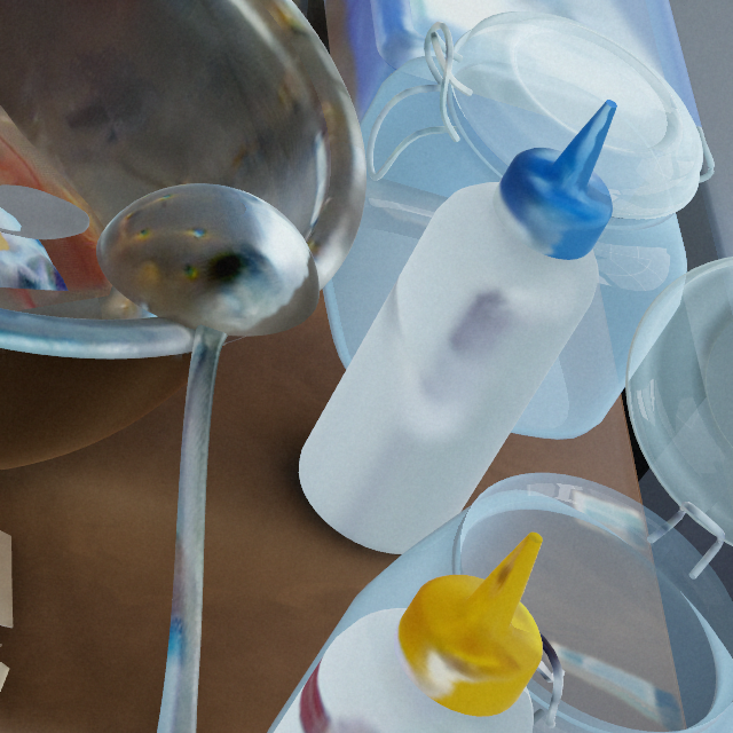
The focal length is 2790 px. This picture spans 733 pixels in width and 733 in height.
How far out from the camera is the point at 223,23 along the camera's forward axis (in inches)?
36.24

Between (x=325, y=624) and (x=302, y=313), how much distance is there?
0.398 ft

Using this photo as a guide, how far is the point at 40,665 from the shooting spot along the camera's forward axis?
80.3 centimetres

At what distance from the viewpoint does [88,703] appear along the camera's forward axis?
80.0 centimetres

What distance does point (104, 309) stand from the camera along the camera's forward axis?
923 millimetres

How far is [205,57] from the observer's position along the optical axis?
927mm

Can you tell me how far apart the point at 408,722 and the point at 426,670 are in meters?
0.014

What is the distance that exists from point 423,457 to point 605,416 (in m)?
0.150

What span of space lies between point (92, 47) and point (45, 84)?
0.071ft

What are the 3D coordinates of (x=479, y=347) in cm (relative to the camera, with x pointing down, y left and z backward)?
(-0.6, -3.4, -83.8)

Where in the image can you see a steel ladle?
(261, 258)

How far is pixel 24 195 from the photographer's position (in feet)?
2.992

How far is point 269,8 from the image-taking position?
908mm

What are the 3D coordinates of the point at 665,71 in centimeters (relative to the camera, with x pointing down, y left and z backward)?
(-11.2, -11.3, -105.7)

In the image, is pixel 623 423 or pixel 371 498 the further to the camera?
pixel 623 423

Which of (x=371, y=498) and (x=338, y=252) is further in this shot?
(x=371, y=498)

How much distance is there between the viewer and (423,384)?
851 millimetres

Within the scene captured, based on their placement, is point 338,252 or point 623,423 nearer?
point 338,252

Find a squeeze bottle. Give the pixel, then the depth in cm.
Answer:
(440, 391), 85.0 cm
